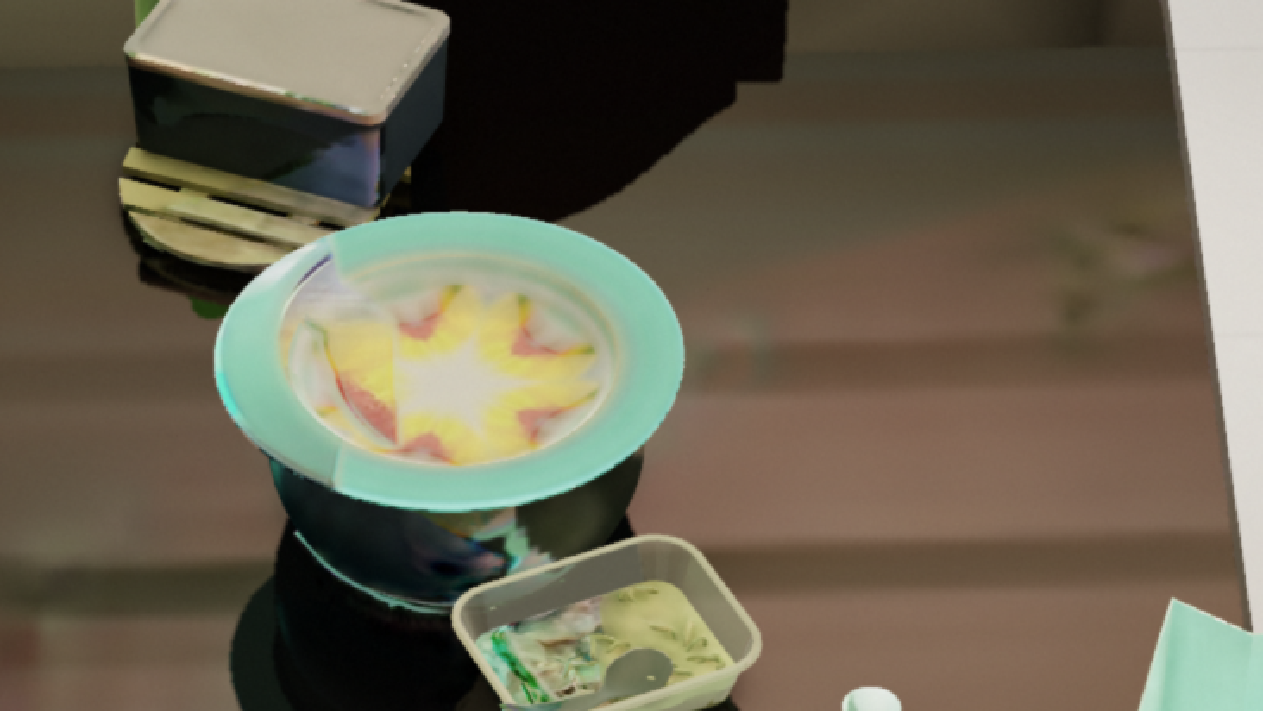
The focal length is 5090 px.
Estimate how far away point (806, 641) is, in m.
2.732
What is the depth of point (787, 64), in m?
3.120
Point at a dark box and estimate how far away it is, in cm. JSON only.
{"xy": [209, 140], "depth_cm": 301.3}
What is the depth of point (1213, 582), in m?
2.761
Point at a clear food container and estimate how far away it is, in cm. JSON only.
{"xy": [559, 589], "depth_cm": 272.8}
